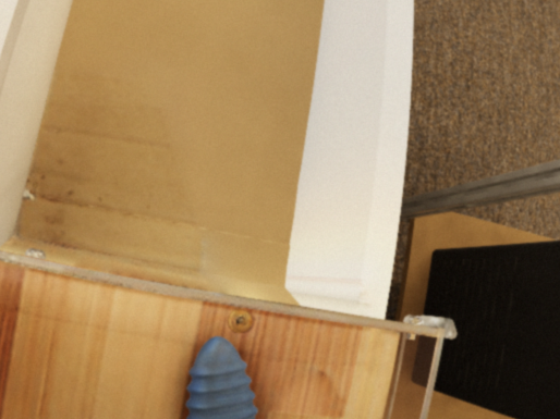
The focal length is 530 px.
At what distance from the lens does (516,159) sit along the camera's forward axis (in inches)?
35.20

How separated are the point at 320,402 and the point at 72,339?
90mm

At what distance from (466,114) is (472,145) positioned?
0.174 ft

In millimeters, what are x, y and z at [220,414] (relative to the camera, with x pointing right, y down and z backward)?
(-17, 64, -155)

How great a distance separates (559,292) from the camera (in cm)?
40.5

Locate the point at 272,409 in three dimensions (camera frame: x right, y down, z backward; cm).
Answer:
(-0.1, 7.0, -17.5)

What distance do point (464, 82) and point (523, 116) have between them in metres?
0.146

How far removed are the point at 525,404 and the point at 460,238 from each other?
0.259m

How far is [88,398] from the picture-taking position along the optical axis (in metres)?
0.156

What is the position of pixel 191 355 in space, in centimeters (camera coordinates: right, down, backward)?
(-2.9, 4.9, -16.8)

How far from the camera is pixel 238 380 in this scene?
16.1cm

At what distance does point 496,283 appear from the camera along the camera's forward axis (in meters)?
0.485

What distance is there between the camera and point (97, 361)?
15.9 centimetres

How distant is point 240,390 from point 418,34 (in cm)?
82.2

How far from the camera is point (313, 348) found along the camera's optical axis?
0.182 m

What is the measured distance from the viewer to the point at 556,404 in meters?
0.373

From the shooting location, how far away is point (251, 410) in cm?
16.0
